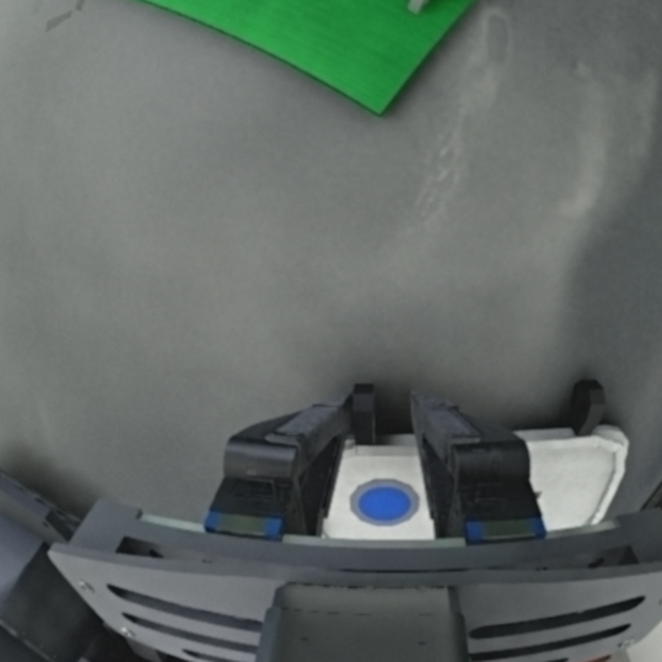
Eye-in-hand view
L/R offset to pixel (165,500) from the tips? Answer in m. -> Left: 0.136m.
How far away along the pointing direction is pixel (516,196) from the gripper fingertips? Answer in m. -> 0.009m.
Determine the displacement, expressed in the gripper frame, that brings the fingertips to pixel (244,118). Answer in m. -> Left: 0.052m / up: 0.117m / forward: 0.011m.
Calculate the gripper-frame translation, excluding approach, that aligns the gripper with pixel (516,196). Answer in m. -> Right: 0.052m / up: 0.086m.
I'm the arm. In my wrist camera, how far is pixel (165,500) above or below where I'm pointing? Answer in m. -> Down: 0.085m.
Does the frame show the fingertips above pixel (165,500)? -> Yes.
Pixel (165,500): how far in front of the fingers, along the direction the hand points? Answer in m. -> 0.008m.
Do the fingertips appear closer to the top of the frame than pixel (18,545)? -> Yes.
